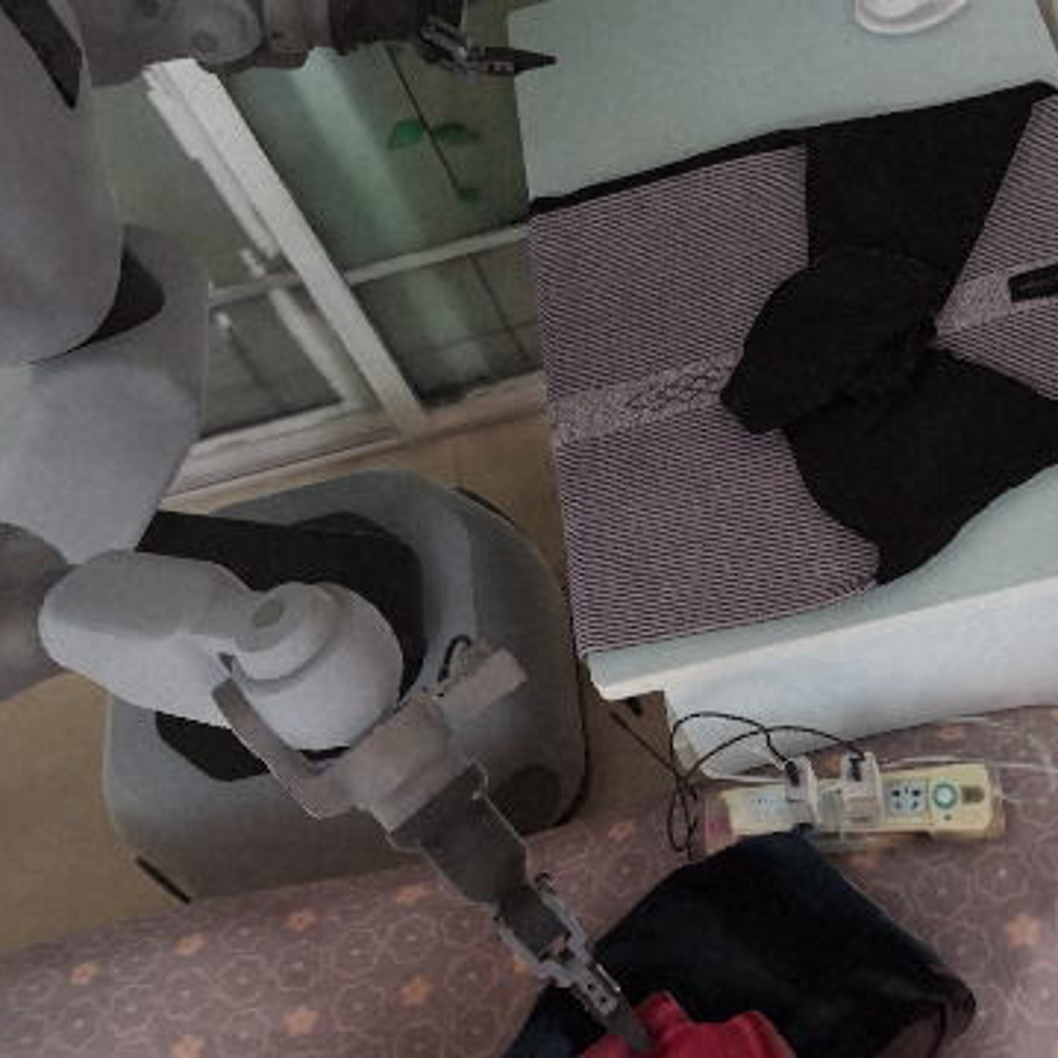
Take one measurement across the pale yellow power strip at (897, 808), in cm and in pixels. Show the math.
Real span: about 24.0 cm
Endpoints: (706, 830), (1001, 797)
Span in the image = sqrt((1001 - 706)^2 + (830 - 797)^2) = 297 px
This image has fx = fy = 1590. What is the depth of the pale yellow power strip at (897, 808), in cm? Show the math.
Distance = focal length * real span / span in the image = 1590 * 24.0 / 297 = 128.5 cm
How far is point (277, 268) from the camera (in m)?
2.010
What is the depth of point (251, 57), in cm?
139.9
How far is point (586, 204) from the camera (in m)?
1.456
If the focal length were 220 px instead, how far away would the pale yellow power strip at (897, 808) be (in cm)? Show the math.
Distance = focal length * real span / span in the image = 220 * 24.0 / 297 = 17.8 cm
